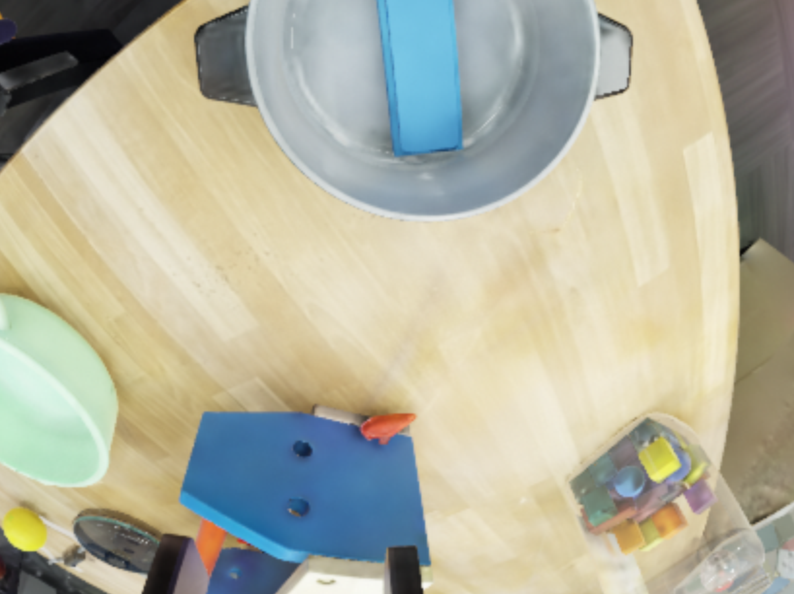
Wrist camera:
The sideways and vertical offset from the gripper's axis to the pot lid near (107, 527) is 22.7 centimetres left and 28.2 centimetres down.
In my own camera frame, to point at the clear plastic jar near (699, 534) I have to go down.
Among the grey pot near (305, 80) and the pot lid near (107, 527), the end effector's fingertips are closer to the grey pot.
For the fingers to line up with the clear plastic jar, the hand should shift 26.0 centimetres right.
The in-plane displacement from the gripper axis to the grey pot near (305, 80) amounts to 0.5 centimetres left and 10.9 centimetres up.
